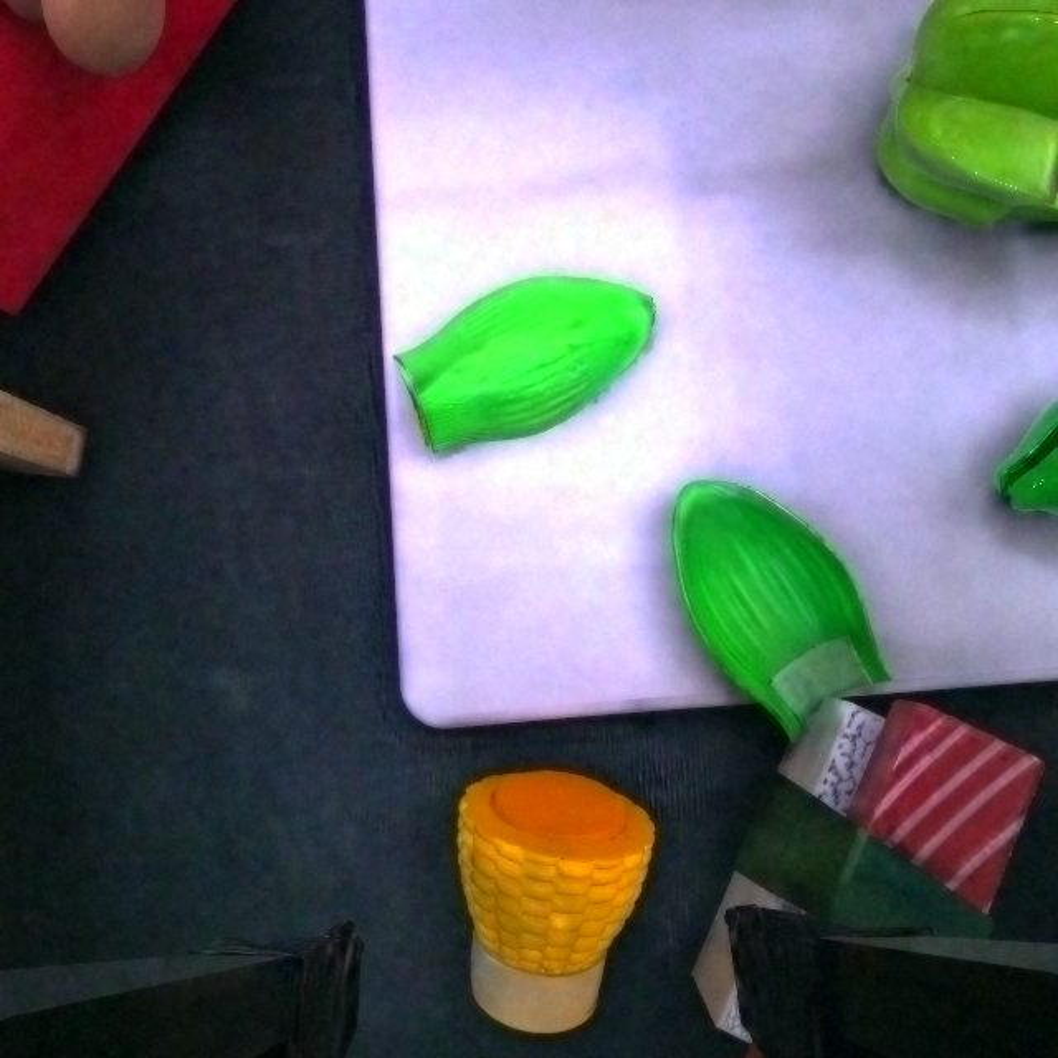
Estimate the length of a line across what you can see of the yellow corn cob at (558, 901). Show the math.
True size ≈ 3.2 cm
Edges: (468, 901), (634, 901)
Size in pixels = 634 − 468 = 166 px
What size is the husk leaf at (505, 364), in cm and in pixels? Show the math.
True size ≈ 5.8 cm
Edges: (411, 399), (656, 311)
Size in pixels = √((656 − 411)² + (399 − 311)²) = 260 px
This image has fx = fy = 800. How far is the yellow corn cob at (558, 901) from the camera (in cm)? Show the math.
Distance from the camera = focal length × true size ÷ size in pixels = 800 × 3.2 ÷ 166 = 15.4 cm
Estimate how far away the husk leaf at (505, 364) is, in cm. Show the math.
Distance from the camera = focal length × true size ÷ size in pixels = 800 × 5.8 ÷ 260 = 17.8 cm
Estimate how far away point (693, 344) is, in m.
0.184
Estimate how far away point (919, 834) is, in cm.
14.2
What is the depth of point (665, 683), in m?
0.174
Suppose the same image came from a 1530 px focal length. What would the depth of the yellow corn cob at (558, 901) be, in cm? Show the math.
Distance from the camera = focal length × true size ÷ size in pixels = 1530 × 3.2 ÷ 166 = 29.5 cm
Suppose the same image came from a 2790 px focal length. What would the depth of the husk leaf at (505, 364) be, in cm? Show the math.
Distance from the camera = focal length × true size ÷ size in pixels = 2790 × 5.8 ÷ 260 = 62.2 cm
